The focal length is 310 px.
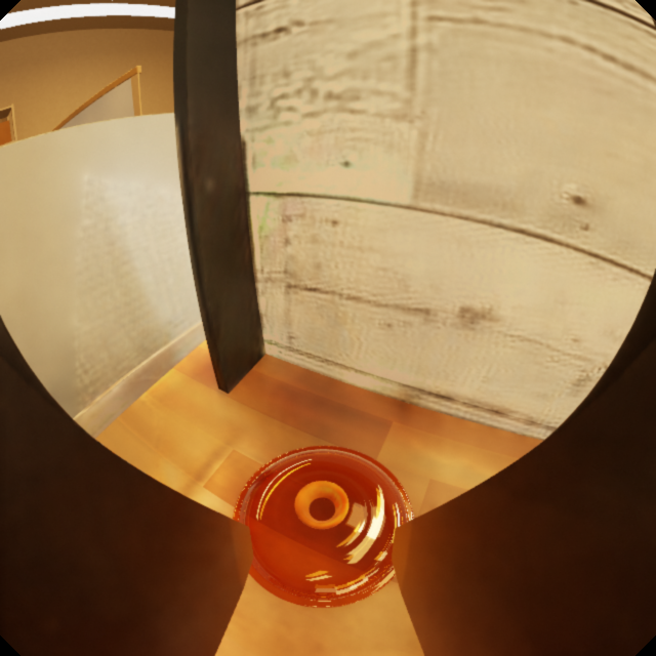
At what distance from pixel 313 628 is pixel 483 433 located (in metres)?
0.14

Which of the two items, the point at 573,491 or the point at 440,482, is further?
the point at 440,482

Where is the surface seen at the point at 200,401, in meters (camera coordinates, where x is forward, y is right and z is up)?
(0.192, -0.085, -0.049)

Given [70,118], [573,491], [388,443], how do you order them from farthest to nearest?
[70,118] → [388,443] → [573,491]

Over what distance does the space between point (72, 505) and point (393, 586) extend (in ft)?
0.46

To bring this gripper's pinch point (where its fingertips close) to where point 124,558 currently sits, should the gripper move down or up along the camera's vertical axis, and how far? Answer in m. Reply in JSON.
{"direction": "up", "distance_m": 0.031}

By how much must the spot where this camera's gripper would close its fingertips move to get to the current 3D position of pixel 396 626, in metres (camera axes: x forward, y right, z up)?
(0.018, 0.030, -0.070)

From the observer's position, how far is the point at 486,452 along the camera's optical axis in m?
0.16

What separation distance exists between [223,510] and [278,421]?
0.211 ft

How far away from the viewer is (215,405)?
18.9 centimetres

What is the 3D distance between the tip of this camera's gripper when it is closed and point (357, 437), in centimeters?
10.6

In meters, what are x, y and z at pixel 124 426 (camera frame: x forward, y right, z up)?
(0.169, -0.136, -0.066)

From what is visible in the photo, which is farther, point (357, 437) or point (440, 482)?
point (357, 437)

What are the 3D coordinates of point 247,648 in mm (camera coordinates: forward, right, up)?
(76, -34, -133)

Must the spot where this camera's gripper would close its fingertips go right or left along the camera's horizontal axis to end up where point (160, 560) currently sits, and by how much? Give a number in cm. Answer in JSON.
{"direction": "left", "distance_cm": 2.0}

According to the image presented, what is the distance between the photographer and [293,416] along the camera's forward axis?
7.23 inches

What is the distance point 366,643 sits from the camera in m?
0.08

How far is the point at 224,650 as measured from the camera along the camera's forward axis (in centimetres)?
7.4

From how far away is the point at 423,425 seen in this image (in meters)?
0.17

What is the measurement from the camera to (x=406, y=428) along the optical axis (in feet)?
0.57

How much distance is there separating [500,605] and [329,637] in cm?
11.7

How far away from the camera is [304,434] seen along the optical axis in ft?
0.57

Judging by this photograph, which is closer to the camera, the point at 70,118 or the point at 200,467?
the point at 200,467

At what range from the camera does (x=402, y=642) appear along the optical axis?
79 mm

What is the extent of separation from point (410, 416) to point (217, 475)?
0.389 feet

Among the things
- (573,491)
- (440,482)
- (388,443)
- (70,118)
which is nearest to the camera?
(573,491)

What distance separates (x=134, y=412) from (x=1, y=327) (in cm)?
20.8
